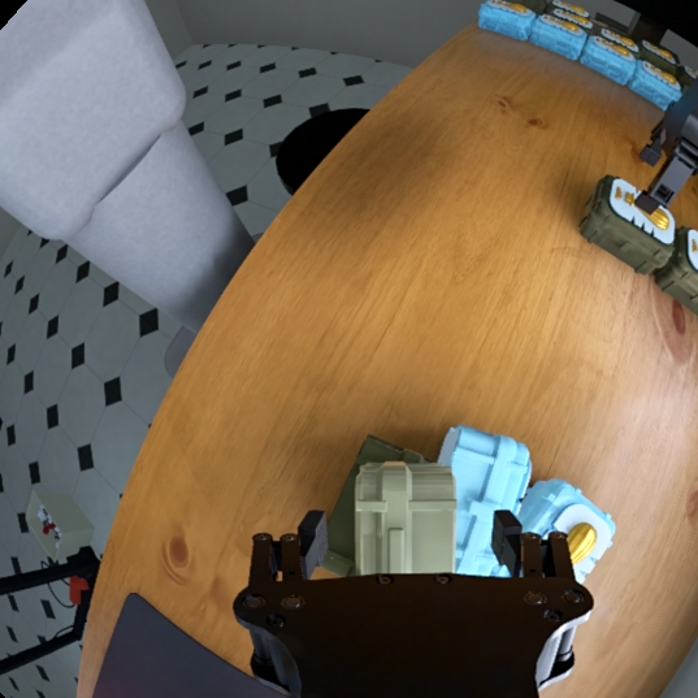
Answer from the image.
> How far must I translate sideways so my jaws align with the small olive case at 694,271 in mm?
right 289 mm
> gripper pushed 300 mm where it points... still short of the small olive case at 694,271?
no
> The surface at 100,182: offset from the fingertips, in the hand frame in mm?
left 234 mm, then up 207 mm, then forward 48 mm
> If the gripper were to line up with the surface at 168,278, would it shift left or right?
left
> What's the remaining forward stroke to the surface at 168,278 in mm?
about 187 mm
